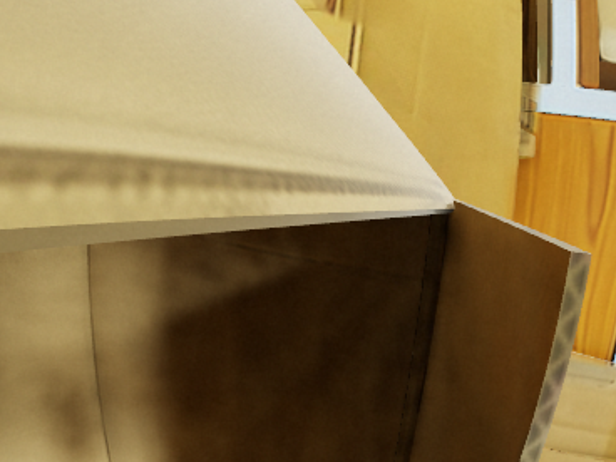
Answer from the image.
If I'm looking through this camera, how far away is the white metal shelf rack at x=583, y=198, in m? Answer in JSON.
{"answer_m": 0.319}
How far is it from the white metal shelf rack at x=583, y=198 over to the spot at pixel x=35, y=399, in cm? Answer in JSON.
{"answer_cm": 46.7}
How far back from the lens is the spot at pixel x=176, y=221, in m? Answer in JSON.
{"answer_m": 0.043}
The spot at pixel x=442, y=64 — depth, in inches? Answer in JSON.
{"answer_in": 13.7}
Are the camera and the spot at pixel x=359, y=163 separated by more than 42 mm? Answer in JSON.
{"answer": true}
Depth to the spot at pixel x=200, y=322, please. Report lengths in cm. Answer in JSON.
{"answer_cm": 26.2}
